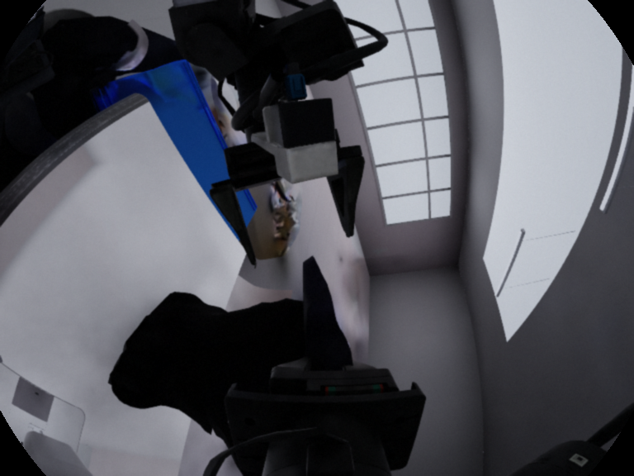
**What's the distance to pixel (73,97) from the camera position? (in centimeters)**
Pixel (73,97) has a depth from the camera of 29.9 cm.

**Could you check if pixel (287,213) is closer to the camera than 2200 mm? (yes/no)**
Yes.

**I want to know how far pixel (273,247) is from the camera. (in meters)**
The camera sees pixel (273,247) at a depth of 1.756 m.

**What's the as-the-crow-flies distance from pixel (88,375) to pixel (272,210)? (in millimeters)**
Pixel (272,210) lies at a distance from pixel (88,375) of about 1361 mm.

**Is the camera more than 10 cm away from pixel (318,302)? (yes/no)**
Yes.

